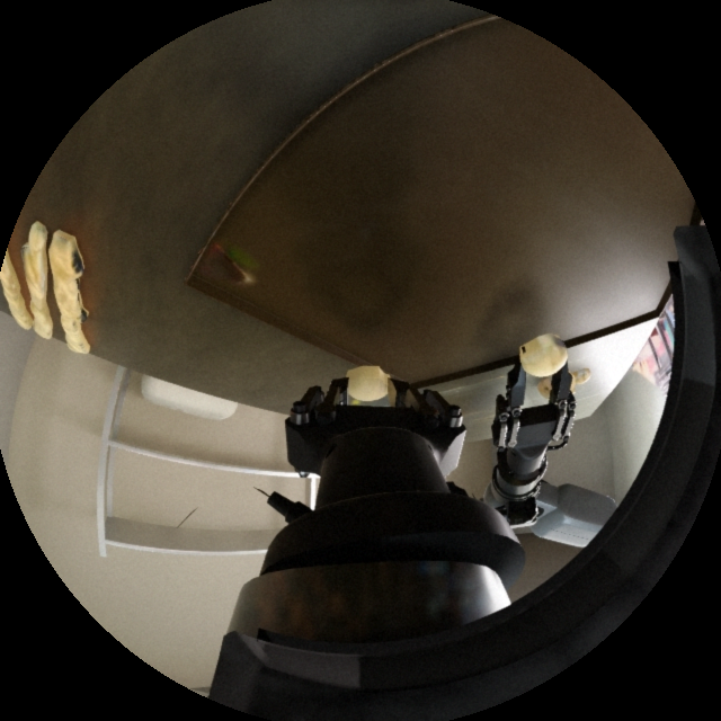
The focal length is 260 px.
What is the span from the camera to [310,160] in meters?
0.111

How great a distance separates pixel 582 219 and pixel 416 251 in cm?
14.1

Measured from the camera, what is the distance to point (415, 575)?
28 millimetres

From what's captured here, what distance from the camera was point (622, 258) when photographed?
0.137 meters

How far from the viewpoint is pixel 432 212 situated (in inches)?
5.67

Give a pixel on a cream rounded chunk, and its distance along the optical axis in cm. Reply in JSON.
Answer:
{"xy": [365, 389], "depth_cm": 21.1}

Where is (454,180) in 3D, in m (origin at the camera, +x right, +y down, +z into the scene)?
(0.056, -0.108, 0.120)

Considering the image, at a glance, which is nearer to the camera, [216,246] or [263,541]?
[216,246]

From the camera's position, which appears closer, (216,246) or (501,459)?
(216,246)

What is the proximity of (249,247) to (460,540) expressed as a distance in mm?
207

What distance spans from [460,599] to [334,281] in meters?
0.217

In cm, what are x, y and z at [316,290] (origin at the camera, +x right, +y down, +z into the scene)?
(-4.0, -6.3, 22.2)

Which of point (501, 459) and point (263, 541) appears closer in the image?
point (501, 459)

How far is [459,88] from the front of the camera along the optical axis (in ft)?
0.217

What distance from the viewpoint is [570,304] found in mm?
215

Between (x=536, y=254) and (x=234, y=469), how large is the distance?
4.913ft

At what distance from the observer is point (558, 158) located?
8.6 centimetres

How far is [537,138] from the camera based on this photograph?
0.079 metres
